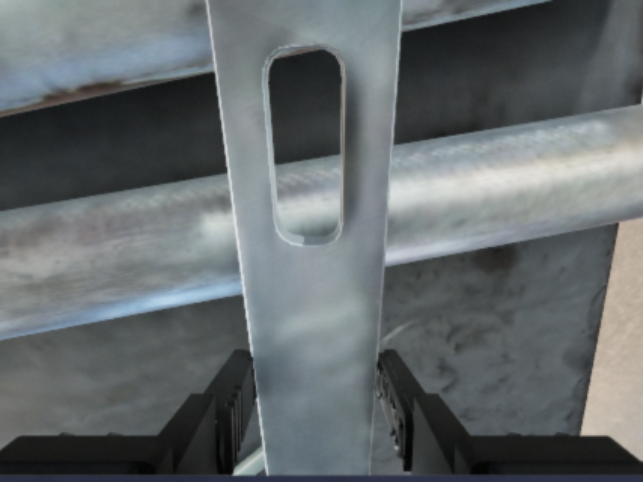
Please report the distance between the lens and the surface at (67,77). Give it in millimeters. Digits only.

115

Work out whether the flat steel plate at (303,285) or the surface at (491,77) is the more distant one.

surface at (491,77)

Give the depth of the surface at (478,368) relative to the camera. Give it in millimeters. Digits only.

279

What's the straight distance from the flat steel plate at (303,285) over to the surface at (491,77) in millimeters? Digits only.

148

